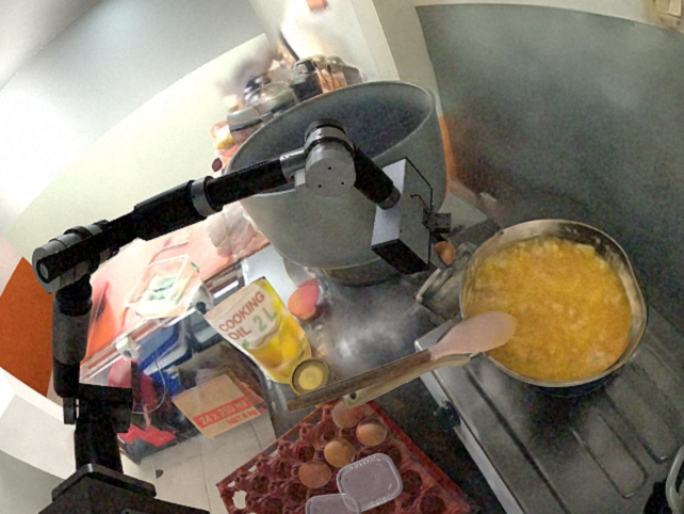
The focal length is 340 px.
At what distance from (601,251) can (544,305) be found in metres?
0.152

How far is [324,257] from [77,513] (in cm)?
63.7

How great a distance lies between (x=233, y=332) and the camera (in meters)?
0.593

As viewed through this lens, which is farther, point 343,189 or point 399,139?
point 399,139

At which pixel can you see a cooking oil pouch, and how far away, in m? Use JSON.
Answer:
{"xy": [260, 328], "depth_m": 0.614}

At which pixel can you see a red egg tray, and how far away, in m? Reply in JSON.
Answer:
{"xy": [262, 461], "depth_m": 0.455}

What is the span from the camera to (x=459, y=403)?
0.451 meters

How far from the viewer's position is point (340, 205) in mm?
568

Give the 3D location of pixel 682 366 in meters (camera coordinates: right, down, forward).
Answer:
(0.533, 0.166, 0.319)

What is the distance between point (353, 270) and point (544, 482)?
1.978 ft

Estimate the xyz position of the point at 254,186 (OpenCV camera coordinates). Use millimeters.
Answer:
(-97, -79, 363)

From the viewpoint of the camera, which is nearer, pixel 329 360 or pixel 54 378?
pixel 54 378

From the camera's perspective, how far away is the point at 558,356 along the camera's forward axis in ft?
1.216

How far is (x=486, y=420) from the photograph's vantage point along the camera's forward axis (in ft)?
1.370

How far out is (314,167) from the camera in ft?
1.059

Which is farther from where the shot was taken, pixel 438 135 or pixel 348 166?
pixel 438 135

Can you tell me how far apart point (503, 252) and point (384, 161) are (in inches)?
9.75

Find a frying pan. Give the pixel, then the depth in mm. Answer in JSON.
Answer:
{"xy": [612, 251], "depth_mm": 415}

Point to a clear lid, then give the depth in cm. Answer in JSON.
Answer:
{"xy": [326, 513], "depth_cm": 36.5}

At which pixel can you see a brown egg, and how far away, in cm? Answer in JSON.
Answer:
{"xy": [370, 436], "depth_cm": 41.5}

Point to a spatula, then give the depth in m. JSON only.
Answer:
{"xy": [471, 340], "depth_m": 0.400}

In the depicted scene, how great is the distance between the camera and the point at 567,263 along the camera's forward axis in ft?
1.489

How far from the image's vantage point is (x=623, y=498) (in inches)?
10.00
